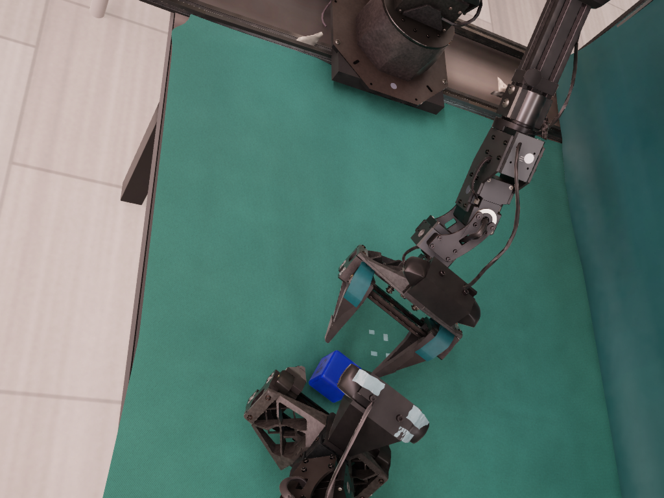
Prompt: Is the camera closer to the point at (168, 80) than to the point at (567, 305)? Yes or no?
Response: yes

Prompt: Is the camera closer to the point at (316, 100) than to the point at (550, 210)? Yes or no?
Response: yes

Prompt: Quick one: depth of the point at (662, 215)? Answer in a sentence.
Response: Along the camera's viewing axis, the point at (662, 215) is 39.6 inches out.

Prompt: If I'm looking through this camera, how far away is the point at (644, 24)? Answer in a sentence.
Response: The camera's distance to the point at (644, 24) comes out to 44.2 inches.

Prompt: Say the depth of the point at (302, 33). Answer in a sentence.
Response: Along the camera's viewing axis, the point at (302, 33) is 39.5 inches out.

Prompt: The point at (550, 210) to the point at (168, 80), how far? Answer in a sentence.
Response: The straight-line distance between the point at (550, 210) and the point at (168, 80) is 25.3 inches.

